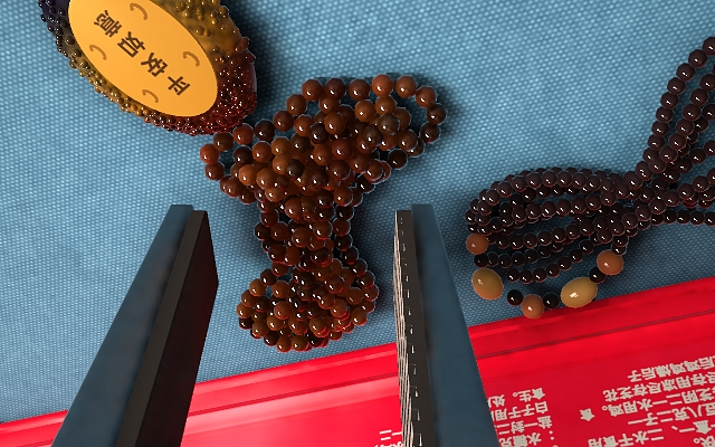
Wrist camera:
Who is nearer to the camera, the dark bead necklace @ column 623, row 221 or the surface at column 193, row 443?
The dark bead necklace @ column 623, row 221.
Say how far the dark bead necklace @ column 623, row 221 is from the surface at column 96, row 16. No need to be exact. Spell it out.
Eleven centimetres.
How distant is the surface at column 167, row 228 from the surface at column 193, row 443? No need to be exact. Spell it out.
Seven centimetres.
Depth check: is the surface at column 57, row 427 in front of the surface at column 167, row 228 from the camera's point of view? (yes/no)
No.
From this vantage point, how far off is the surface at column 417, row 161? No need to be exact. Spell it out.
Fourteen centimetres.
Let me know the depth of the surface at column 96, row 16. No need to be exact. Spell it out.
Eleven centimetres.
